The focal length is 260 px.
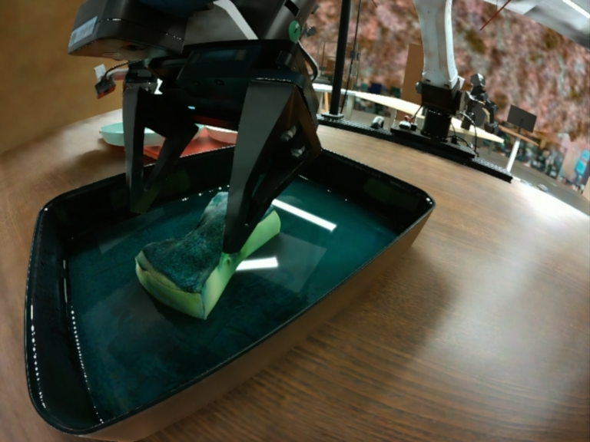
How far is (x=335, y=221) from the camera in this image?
215 mm

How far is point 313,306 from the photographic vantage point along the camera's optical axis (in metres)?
0.09

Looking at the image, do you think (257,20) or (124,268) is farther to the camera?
(124,268)

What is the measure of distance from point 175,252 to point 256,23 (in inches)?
5.25

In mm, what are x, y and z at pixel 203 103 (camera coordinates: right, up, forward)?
(-60, 77, 151)

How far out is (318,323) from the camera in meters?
0.12

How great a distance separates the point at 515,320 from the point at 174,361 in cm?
22.8

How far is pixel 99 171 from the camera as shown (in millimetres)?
289

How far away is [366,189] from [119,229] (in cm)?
21.9

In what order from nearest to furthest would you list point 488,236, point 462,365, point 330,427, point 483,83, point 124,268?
point 330,427 → point 462,365 → point 124,268 → point 488,236 → point 483,83

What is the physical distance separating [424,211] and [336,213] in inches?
2.98

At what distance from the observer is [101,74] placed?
33.4 centimetres

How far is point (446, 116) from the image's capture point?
0.45 metres

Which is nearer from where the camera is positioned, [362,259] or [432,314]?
[432,314]

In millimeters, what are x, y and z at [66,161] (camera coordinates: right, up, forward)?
(-401, 105, 322)

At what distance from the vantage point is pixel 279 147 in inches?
5.37

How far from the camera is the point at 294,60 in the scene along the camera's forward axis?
0.10 meters

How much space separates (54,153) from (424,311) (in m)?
0.66

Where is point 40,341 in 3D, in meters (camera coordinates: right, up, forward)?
(-0.104, -0.049, 0.061)

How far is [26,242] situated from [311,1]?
32.3 centimetres

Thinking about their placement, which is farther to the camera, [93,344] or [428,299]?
[428,299]

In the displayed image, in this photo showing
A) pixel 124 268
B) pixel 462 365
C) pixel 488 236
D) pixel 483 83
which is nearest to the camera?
pixel 462 365

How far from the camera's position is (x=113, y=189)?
17.6 cm
